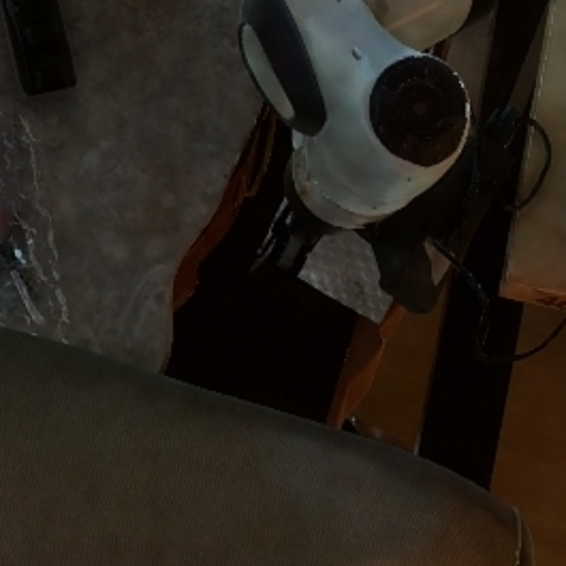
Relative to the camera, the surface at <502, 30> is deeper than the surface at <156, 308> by 0.62 m.
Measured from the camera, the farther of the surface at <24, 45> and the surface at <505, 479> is the surface at <505, 479>.
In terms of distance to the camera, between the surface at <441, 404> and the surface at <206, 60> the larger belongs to the surface at <441, 404>.
